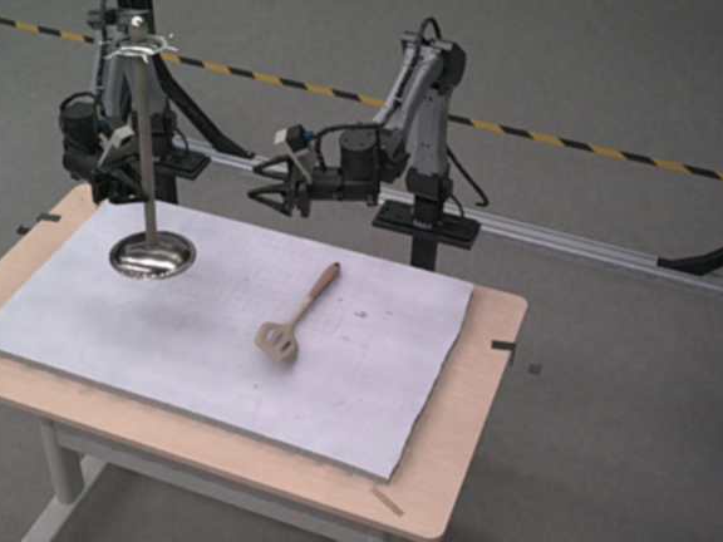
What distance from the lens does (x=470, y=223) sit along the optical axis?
208.3 cm

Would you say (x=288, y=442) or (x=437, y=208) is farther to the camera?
(x=437, y=208)

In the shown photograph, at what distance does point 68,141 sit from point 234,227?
433 millimetres

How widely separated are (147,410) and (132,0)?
69.92 inches

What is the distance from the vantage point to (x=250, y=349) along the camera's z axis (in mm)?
1801

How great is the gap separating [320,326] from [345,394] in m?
0.173

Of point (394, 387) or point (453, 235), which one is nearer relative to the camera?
point (394, 387)

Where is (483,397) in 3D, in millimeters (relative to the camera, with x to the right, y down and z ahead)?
(211, 217, 1764)

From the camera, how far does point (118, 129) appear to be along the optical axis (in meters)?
1.673

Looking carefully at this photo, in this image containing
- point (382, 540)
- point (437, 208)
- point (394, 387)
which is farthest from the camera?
point (437, 208)

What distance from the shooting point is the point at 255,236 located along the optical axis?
2052 mm

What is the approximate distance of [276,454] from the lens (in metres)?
1.646

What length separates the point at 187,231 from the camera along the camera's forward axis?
2056mm

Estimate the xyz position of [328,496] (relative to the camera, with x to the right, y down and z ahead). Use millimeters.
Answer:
(-52, 351, 1587)

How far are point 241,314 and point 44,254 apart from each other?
449mm

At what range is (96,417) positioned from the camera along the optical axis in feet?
5.548

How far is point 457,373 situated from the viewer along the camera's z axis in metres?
1.806
